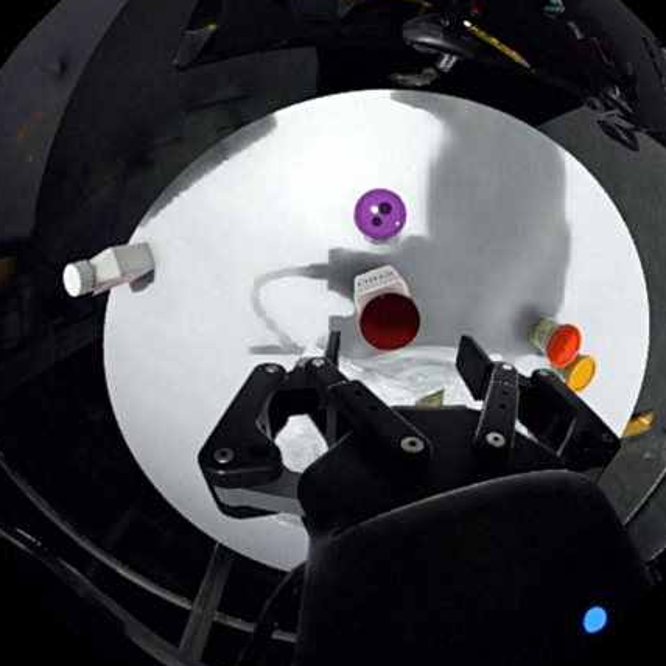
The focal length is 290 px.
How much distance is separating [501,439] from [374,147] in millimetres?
276

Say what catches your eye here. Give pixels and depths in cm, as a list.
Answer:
- rectangular bottle (137, 262): 27.0 cm
- spice jar (394, 282): 21.0 cm

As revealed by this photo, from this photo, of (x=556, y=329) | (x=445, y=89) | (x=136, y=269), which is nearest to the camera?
(x=556, y=329)

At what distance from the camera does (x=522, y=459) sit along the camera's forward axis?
0.068m

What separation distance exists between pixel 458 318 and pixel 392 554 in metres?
0.301

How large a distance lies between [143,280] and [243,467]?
0.345 m

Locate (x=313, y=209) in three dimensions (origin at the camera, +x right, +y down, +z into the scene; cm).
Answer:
(-2.0, -12.4, 27.0)

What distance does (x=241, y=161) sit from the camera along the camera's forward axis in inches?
10.05

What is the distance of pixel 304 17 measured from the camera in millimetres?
142

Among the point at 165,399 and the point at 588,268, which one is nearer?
the point at 588,268

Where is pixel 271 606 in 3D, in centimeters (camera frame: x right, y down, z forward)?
(-1.7, 7.6, 5.3)

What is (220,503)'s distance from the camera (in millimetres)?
73

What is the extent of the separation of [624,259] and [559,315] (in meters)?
0.152

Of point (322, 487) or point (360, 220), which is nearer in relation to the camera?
point (322, 487)

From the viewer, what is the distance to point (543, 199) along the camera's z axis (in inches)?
9.45

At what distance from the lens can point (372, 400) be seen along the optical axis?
89mm

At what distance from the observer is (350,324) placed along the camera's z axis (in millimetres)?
312

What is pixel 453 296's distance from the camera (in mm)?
291
